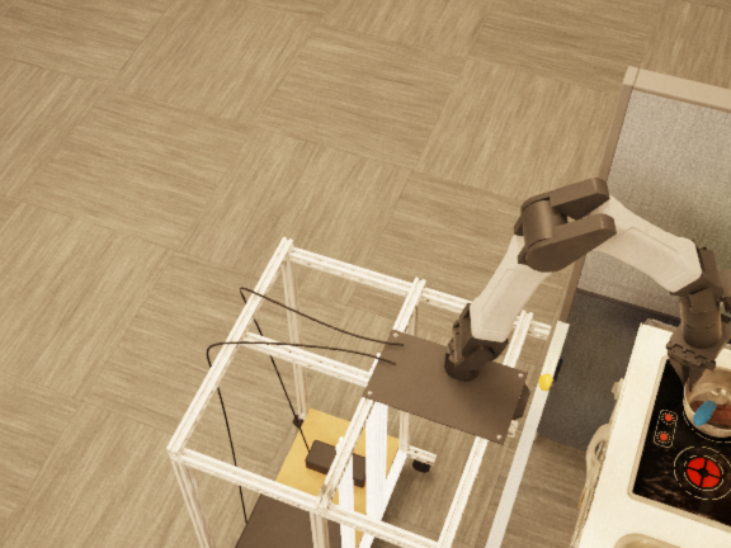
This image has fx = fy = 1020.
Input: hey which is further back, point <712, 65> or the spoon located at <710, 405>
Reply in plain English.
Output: Point <712, 65> is further.
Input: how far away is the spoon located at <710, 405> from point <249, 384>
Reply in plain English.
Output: Roughly 1.20 m.
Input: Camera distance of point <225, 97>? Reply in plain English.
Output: The depth is 3.11 m.
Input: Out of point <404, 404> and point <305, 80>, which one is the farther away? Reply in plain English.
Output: The farther one is point <305, 80>.
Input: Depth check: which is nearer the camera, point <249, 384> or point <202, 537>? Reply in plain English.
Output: Point <202, 537>.
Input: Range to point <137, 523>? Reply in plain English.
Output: That's 2.29 m.
